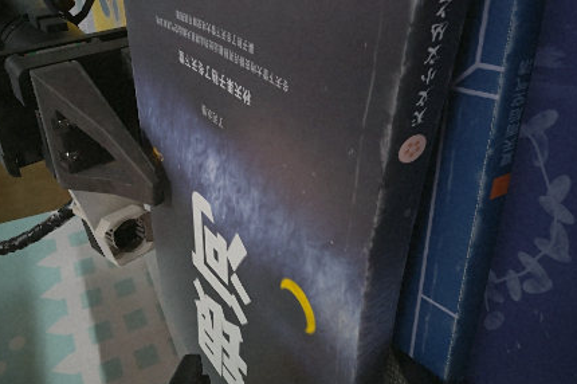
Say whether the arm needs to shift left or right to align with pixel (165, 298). left
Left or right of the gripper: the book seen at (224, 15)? left
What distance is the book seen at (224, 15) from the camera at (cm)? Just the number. 12.3
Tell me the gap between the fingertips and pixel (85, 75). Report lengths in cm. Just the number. 16.0
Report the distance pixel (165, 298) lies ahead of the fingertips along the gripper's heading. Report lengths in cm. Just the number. 11.3
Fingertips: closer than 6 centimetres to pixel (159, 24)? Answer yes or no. No
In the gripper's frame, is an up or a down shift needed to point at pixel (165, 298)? down
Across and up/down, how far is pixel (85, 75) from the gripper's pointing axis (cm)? left: 9.1, up: 4.1
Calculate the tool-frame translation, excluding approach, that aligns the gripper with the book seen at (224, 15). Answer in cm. left: 1.9, up: 8.2
